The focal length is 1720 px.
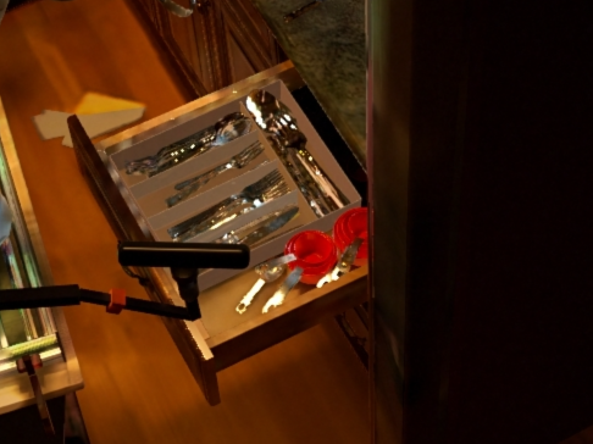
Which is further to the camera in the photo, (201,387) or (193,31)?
(193,31)

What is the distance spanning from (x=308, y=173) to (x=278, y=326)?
30.1cm

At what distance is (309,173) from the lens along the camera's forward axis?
286.3 centimetres

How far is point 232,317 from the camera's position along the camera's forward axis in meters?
2.745

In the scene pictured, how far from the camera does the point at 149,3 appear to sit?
3.842 metres

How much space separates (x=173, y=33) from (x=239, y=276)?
1099mm

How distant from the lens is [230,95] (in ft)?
9.542

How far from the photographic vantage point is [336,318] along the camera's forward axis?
3.443 m

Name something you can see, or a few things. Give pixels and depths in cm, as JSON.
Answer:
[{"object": "paper", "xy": [98, 126], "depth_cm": 390.8}, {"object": "metal measuring spoons", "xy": [270, 273], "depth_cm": 278.5}, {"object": "long utensils", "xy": [334, 199], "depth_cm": 283.8}]

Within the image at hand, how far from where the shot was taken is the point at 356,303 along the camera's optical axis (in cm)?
276.3

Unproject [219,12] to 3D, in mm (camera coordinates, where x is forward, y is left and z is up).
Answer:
(3295, 149, 401)

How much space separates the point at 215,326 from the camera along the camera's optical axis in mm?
2738

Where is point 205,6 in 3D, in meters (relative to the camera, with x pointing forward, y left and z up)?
(3.292, 0.174, 0.413)

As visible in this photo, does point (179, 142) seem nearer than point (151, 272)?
No

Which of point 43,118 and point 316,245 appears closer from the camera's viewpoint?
point 316,245

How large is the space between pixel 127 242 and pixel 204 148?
62.1cm

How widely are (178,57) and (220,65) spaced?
37.9 centimetres

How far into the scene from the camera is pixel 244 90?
2.918 m
